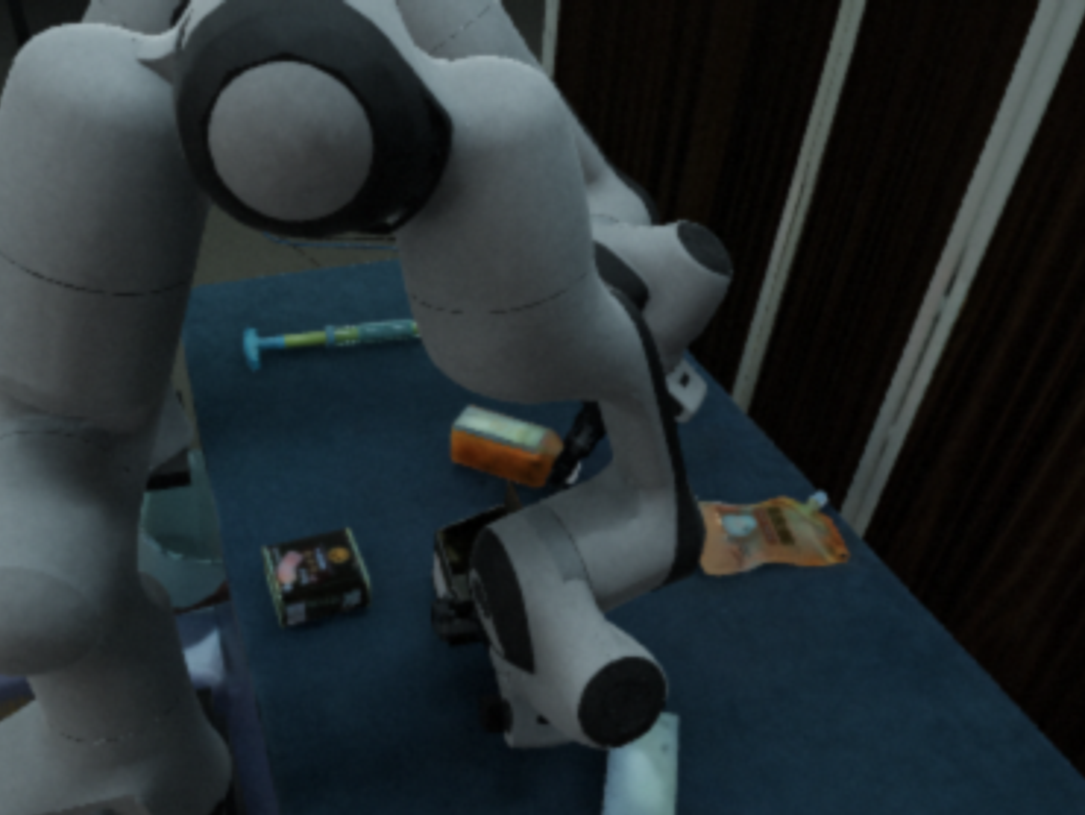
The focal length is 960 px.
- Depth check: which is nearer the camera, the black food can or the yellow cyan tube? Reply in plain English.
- Comparing the black food can and the yellow cyan tube, the smaller distance from the camera belongs to the black food can.
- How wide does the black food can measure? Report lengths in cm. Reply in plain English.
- Side to side, the width of the black food can is about 10.8 centimetres.
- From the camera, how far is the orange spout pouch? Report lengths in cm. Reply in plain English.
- The orange spout pouch has a depth from the camera of 111.1 centimetres.
